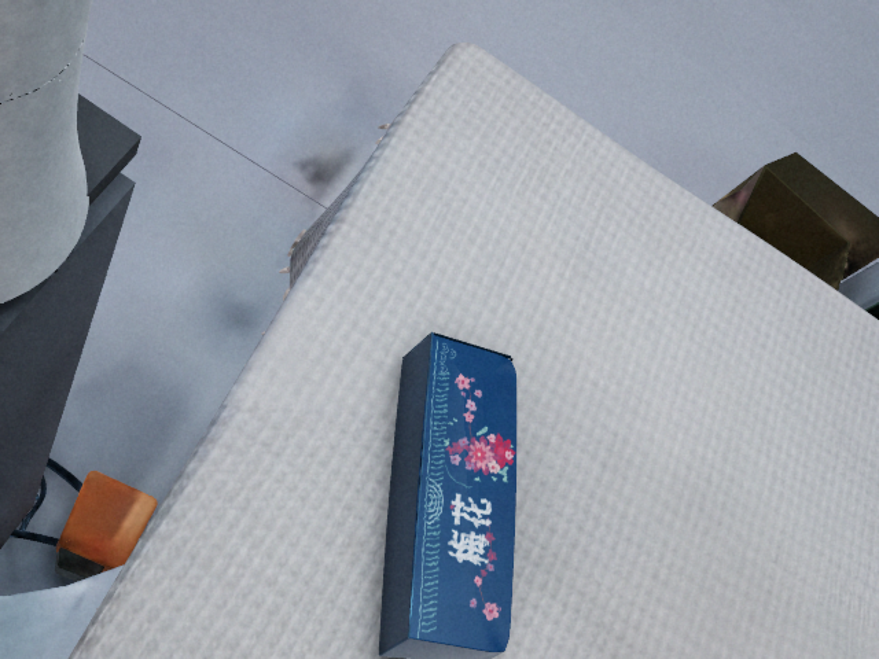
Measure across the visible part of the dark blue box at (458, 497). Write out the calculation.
Actual size: about 6.7 cm
Edges: (389, 493), (516, 501)
Size in the image = sqrt((516 - 389)^2 + (501 - 493)^2) = 127 px
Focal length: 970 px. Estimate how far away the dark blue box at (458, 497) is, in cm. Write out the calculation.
Distance from the camera = focal length * actual size / size in the image = 970 * 6.7 / 127 = 51.2 cm
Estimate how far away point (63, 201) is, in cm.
45.3
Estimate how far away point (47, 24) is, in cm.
32.8
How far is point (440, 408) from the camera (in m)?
0.510
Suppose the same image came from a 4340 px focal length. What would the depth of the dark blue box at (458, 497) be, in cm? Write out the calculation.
Distance from the camera = focal length * actual size / size in the image = 4340 * 6.7 / 127 = 229.0 cm
